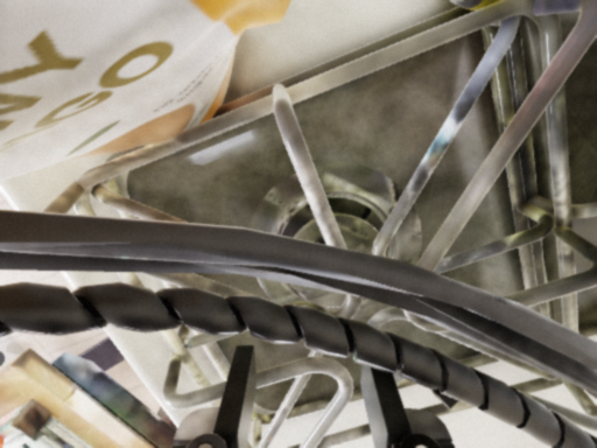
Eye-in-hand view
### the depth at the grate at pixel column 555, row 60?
Approximately 10.0 cm

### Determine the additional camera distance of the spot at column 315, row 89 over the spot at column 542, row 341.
Approximately 6.8 cm

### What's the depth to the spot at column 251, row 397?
Approximately 12.0 cm

